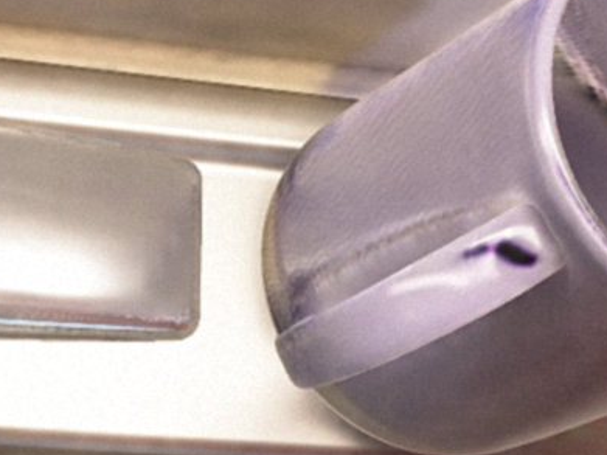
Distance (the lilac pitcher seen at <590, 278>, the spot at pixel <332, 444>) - 0.150 m
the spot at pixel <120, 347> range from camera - 0.485 m
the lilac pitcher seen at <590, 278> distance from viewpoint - 0.366 m
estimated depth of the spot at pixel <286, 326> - 0.482 m
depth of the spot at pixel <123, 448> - 0.479 m
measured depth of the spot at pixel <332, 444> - 0.497 m
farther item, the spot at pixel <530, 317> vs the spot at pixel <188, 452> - The spot at pixel <188, 452>
